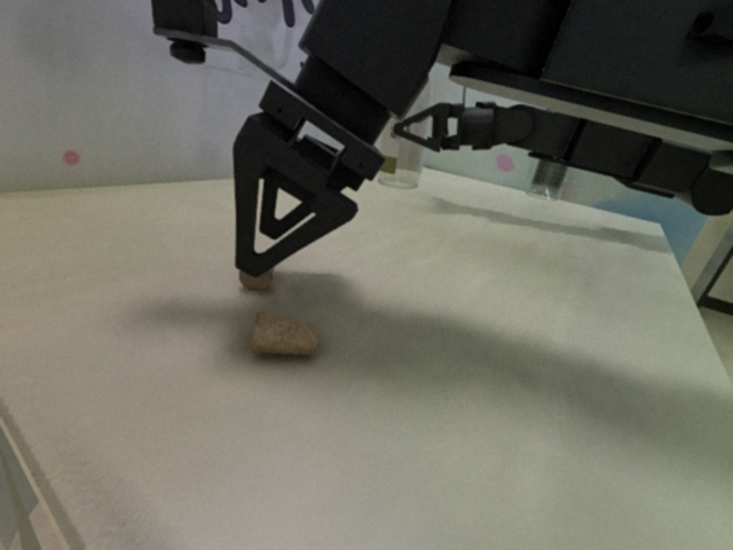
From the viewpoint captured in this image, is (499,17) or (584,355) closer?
(499,17)

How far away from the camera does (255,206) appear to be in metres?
0.193

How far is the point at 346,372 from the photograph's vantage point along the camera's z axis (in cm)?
18.8

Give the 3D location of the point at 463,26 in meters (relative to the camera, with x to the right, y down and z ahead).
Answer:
(0.047, -0.121, 0.172)

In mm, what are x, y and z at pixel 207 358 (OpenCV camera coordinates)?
(-82, 43, 183)

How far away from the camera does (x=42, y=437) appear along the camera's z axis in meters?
0.132

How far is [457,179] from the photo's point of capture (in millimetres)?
939

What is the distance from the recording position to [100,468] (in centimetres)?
12.5

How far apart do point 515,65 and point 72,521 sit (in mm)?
259

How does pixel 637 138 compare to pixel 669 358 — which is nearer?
pixel 669 358

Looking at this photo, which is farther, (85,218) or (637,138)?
(637,138)

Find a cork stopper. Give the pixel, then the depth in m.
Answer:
(291, 338), 0.186 m

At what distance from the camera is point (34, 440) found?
5.12 inches

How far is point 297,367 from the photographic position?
0.612 feet

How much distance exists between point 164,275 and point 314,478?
0.621 feet

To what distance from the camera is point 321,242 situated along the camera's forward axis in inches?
14.17

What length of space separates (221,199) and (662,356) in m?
0.464

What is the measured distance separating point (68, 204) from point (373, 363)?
35.7 centimetres
